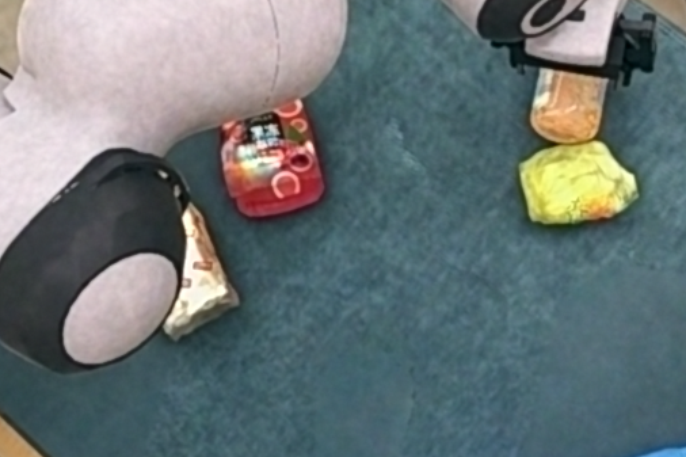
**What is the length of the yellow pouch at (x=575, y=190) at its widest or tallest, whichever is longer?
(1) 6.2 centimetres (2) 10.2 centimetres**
2

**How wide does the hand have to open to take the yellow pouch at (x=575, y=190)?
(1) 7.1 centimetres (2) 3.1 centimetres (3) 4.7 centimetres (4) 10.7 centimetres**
1

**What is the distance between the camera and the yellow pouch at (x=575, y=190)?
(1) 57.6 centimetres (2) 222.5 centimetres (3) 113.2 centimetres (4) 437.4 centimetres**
3

